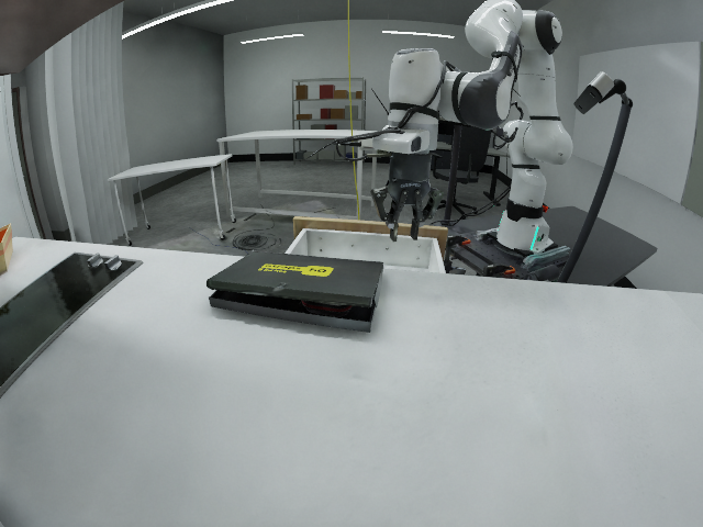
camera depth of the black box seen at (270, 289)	418 millimeters
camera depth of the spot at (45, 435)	200 millimeters
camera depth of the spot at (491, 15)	451 millimeters
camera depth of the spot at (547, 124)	656 millimeters
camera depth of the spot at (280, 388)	326 millimeters
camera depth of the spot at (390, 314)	450 millimeters
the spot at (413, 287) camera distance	515 millimeters
